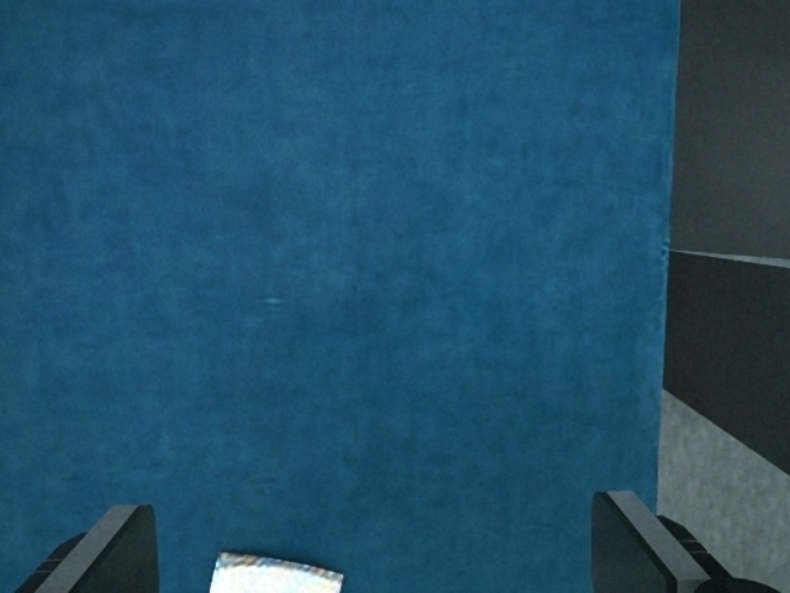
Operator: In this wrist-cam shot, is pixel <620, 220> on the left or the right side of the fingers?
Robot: right
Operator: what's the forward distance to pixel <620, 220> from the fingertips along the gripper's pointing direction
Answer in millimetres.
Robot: approx. 281 millimetres
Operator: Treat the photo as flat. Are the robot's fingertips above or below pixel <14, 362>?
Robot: below
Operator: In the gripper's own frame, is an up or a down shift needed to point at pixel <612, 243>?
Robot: up
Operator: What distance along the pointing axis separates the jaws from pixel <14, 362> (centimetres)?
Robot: approx. 29.5 centimetres
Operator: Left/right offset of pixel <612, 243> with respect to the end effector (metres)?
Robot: right: 0.137 metres
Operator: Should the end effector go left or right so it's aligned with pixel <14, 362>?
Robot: left
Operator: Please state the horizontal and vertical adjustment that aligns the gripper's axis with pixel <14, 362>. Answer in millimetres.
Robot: left: 219 millimetres, then down: 26 millimetres
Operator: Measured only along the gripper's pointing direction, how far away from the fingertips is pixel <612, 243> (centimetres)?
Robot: approx. 28.1 centimetres
